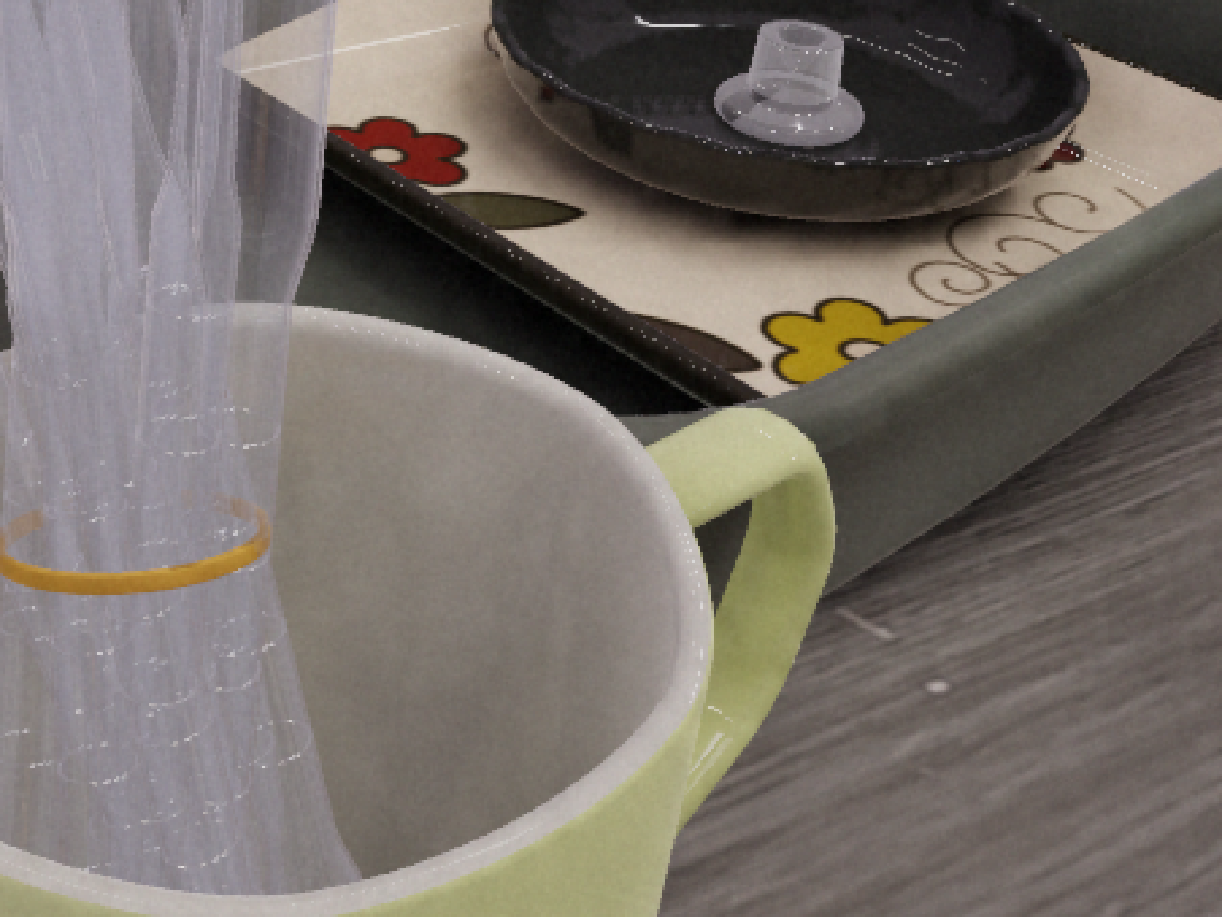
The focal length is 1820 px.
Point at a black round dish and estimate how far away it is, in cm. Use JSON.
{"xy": [952, 58], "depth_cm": 50.6}
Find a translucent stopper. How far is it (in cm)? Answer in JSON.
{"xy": [779, 87], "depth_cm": 46.2}
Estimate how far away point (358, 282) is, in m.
0.408
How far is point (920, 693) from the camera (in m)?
0.308
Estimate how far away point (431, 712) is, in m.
0.206
